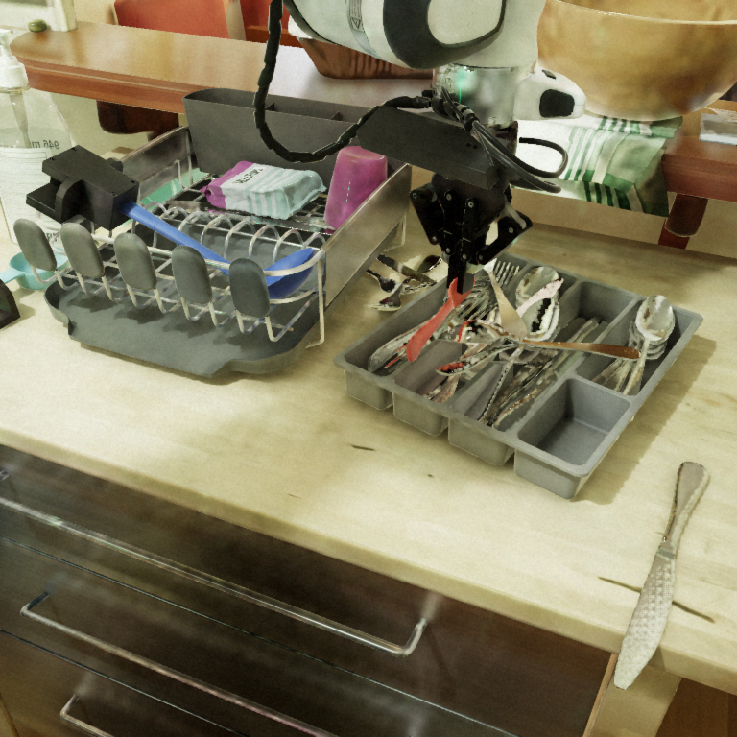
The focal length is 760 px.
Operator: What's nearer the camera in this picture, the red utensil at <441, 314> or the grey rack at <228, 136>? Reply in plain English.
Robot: I'd say the red utensil.
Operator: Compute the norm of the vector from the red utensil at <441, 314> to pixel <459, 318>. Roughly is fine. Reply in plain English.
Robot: 9cm
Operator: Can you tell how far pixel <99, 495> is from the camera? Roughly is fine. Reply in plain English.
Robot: I'd estimate 77cm.
